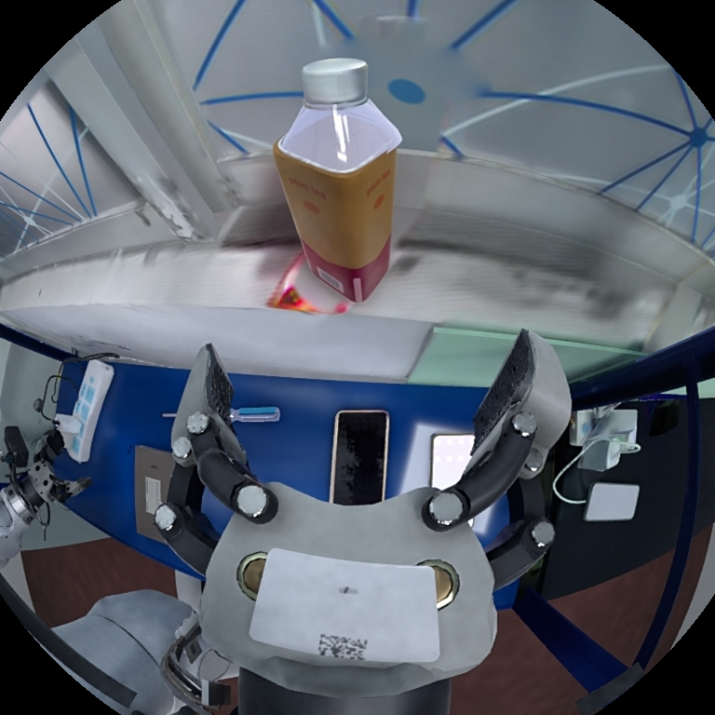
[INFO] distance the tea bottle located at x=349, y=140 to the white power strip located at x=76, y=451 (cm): 76
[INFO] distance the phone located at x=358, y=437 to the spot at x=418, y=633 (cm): 39
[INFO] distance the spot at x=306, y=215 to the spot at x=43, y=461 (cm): 61
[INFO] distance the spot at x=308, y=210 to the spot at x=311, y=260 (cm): 7
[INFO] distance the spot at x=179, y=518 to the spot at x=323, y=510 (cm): 5
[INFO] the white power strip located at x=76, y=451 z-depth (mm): 424
